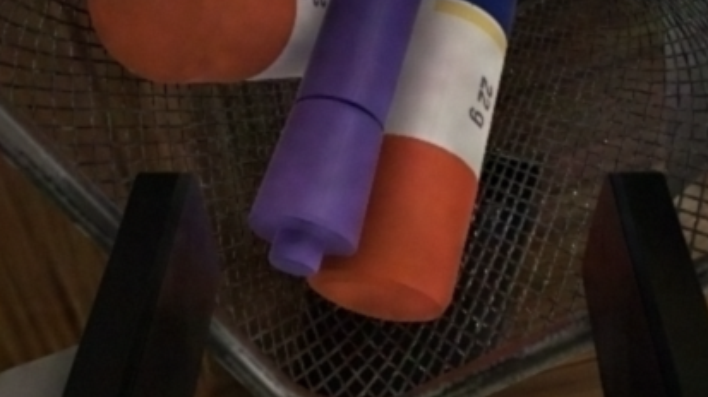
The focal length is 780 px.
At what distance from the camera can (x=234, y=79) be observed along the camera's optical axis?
0.131m

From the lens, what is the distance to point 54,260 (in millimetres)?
262

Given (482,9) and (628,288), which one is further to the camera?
(482,9)

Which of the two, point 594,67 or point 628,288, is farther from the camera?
point 594,67

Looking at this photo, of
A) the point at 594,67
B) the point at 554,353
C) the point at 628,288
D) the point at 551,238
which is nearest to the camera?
the point at 628,288

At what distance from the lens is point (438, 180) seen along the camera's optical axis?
0.132m

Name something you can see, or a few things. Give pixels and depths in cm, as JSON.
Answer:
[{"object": "purple marker", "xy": [306, 173], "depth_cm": 12.0}]

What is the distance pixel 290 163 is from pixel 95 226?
0.029 meters

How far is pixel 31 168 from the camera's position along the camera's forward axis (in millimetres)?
110

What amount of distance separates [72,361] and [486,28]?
9.6 cm

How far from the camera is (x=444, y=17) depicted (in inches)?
5.65

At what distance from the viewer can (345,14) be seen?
13.3 centimetres

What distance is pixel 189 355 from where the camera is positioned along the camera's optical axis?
0.098 meters

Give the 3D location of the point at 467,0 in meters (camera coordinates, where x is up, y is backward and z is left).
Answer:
(0.038, -0.146, -0.022)

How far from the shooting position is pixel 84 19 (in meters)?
0.214

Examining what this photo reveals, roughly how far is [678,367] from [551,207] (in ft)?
0.540

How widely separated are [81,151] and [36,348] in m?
0.086

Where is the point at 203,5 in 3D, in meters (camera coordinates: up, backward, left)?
(0.028, -0.112, 0.021)
